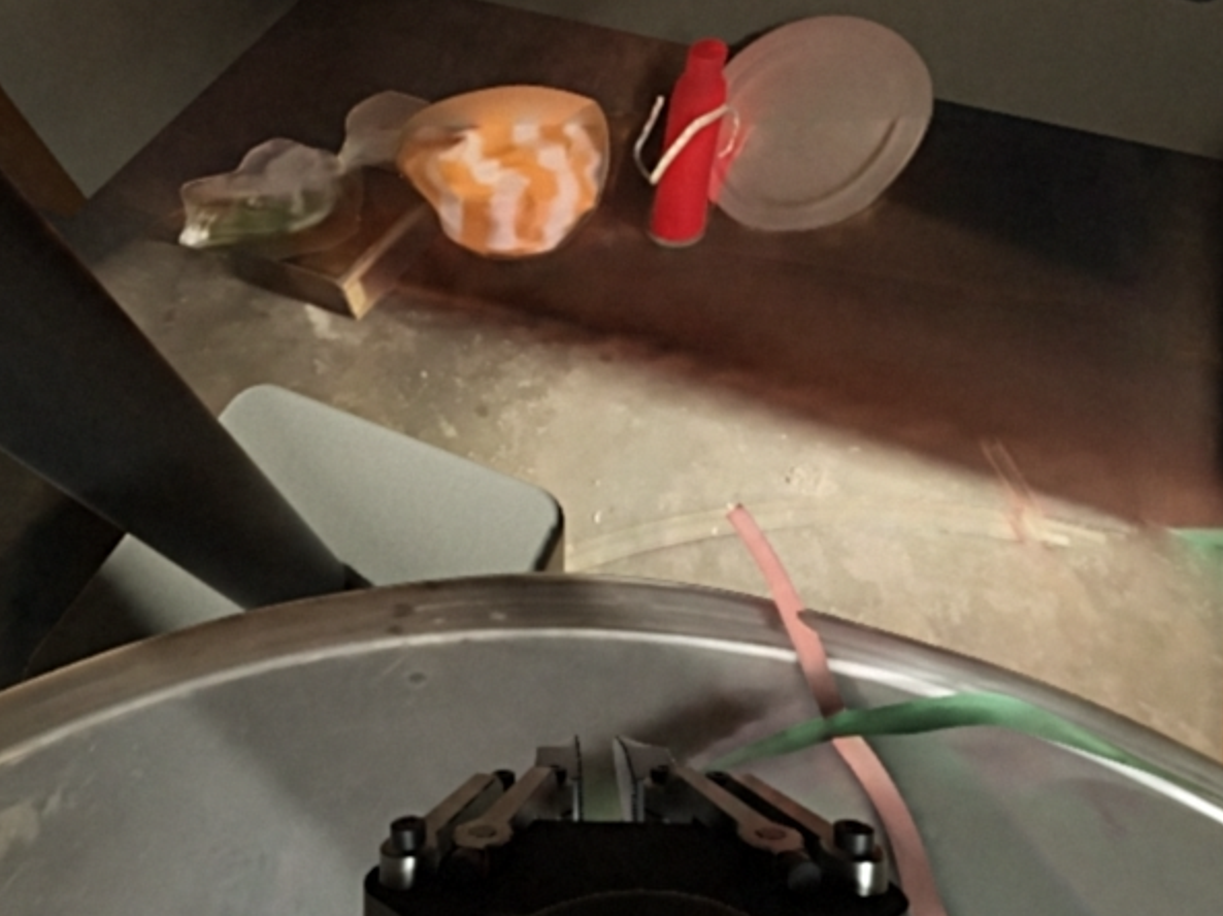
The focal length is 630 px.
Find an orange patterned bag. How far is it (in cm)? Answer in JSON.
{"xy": [500, 207], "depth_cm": 137.4}
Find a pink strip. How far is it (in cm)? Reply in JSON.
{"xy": [914, 873], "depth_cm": 22.8}
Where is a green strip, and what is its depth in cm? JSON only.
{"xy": [962, 708], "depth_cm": 23.9}
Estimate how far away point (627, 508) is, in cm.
119.9
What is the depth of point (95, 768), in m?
0.264
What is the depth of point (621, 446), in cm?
125.6
